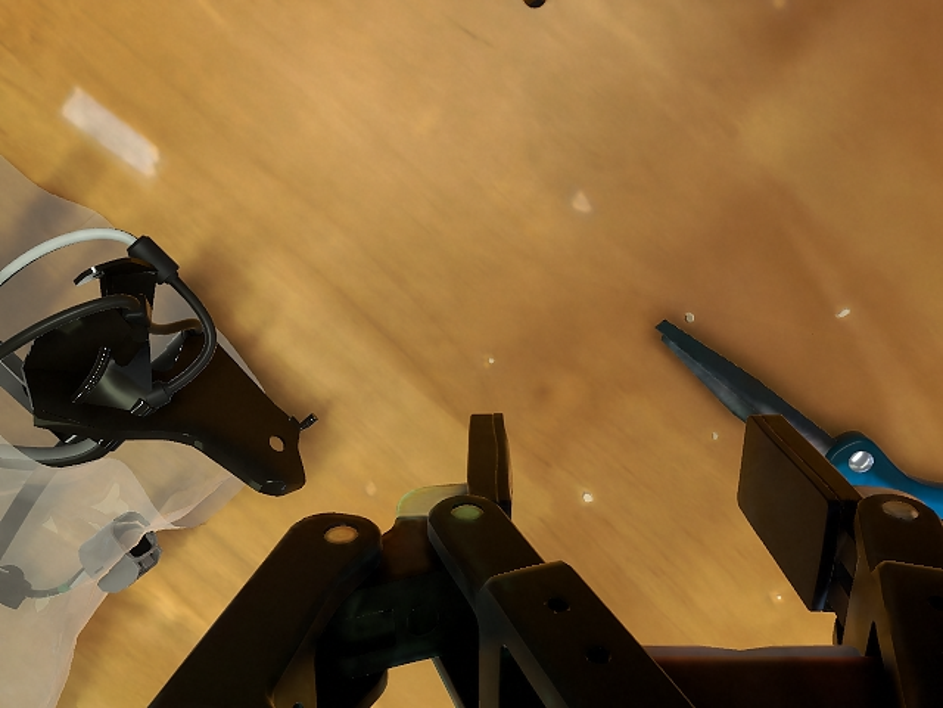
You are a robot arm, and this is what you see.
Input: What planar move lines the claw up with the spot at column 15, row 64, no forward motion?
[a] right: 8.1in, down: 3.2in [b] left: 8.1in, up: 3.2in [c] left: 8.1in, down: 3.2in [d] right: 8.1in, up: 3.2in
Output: b
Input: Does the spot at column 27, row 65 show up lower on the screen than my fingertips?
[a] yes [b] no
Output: b
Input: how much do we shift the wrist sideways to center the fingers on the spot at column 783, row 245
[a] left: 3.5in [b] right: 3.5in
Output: b
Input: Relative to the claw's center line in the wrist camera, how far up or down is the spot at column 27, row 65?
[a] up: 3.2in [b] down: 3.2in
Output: a
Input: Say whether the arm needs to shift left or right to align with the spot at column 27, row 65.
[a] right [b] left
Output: b
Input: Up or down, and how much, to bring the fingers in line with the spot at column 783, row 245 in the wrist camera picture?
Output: up: 0.6in
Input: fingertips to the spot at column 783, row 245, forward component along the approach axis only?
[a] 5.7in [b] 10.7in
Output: a
